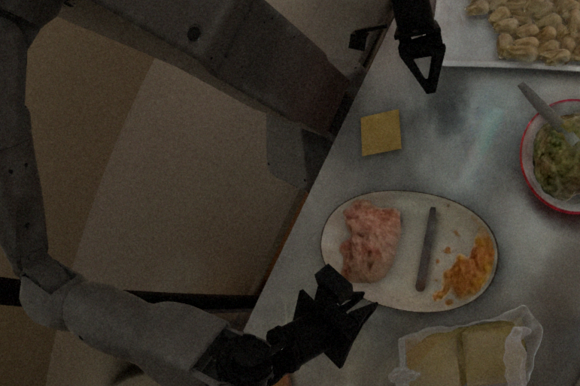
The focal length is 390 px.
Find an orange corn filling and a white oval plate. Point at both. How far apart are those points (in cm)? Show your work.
Orange corn filling: pixel (479, 260), depth ~ 55.7 cm
White oval plate: pixel (459, 230), depth ~ 60.0 cm
Gap in the image plane ~ 4.6 cm
Depth gap = 60.0 - 55.7 = 4.3 cm
Total distance = sqrt(gap in the image plane**2 + depth gap**2) = sqrt(4.6**2 + 4.3**2) = 6.3 cm
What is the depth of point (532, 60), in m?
0.57
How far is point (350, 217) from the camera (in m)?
0.70
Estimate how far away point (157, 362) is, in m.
0.41
